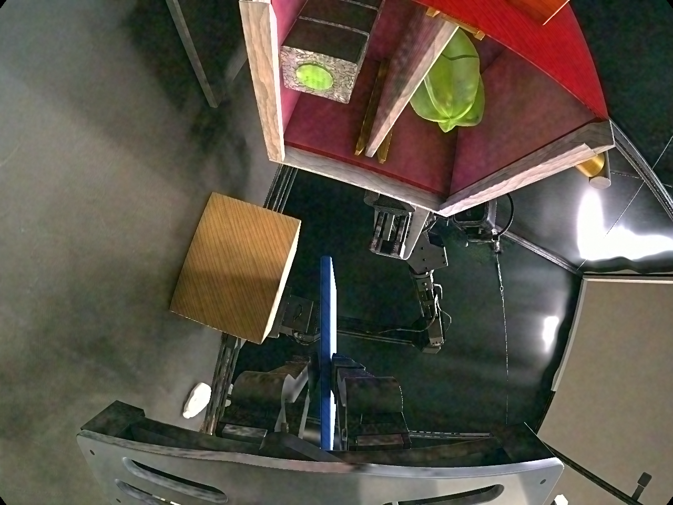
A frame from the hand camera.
distance the block near (231, 276) to the spot at (232, 172) - 13 centimeters
distance the blue rectangular panel near (328, 288) to the shelf near (429, 32) - 14 centimeters
distance the white rounded chunk near (197, 404) to the spot at (250, 151) - 39 centimeters
distance the spot at (451, 142) to the spot at (243, 353) - 80 centimeters
distance the spot at (520, 402) to the spot at (527, 389) - 6 centimeters
